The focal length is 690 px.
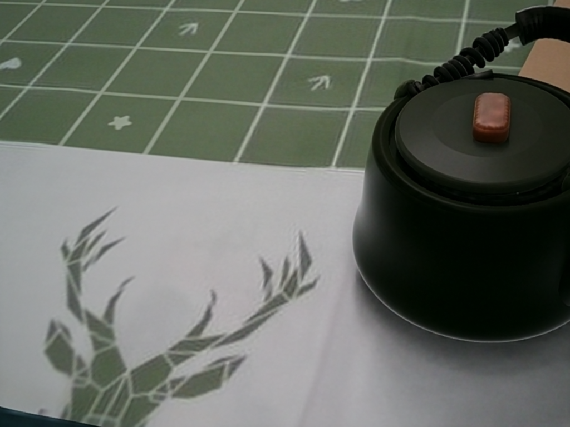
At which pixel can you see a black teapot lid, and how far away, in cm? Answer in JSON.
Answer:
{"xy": [450, 142], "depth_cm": 22.0}

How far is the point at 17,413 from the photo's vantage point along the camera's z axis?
0.813 ft

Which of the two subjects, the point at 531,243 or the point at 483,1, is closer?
the point at 531,243

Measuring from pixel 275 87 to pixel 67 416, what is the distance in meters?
0.208

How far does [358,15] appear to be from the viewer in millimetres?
426

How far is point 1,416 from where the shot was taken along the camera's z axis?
0.814 feet

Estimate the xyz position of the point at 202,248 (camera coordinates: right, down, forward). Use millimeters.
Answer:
(-36, 15, 297)

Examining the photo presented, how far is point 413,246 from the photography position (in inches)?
8.70

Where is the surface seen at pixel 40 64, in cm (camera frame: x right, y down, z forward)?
(-15.0, -9.1, 42.4)

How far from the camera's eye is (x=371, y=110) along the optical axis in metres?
0.355

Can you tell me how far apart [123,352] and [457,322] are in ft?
0.407

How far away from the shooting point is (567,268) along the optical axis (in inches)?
8.50

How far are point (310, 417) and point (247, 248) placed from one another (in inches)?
3.33

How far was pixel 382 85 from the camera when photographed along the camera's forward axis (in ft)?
1.213

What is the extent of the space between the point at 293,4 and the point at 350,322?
0.255 m

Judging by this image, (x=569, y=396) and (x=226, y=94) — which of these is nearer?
(x=569, y=396)

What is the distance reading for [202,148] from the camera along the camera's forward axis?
1.138 feet

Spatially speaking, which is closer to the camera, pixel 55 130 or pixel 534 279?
pixel 534 279
